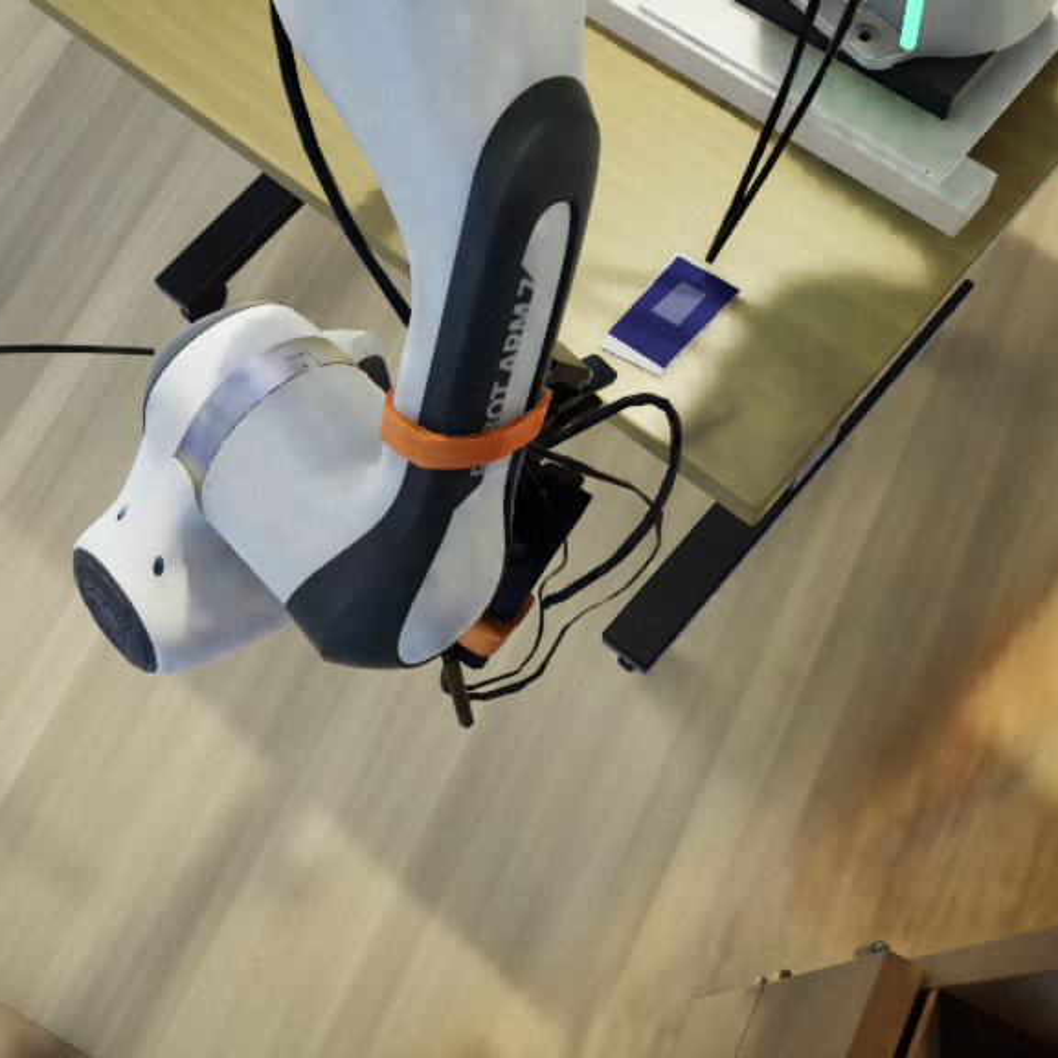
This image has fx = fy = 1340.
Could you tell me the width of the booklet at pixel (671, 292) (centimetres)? 4.9 cm
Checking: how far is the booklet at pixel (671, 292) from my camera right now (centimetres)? 91.3 cm
